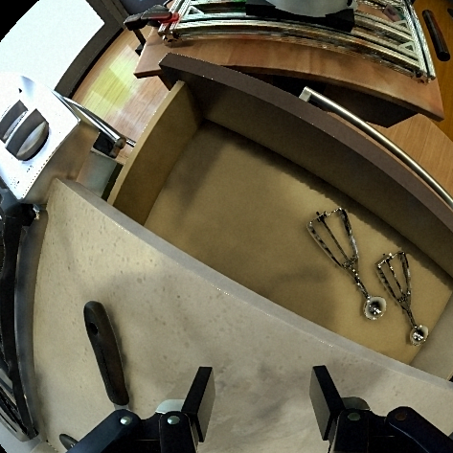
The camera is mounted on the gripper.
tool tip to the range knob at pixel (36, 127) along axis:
3.4 cm
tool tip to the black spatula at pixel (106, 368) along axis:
4.3 cm
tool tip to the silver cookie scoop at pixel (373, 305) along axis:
23.7 cm
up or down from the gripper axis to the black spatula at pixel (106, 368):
down
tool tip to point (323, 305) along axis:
24.3 cm
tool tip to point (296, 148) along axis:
18.7 cm
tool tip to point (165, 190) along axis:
24.5 cm
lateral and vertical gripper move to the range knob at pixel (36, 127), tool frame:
23.3 cm left, 19.4 cm up
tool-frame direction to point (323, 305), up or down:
down
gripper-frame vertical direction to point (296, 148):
up
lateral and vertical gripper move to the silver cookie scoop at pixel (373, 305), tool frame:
20.0 cm right, 5.0 cm down
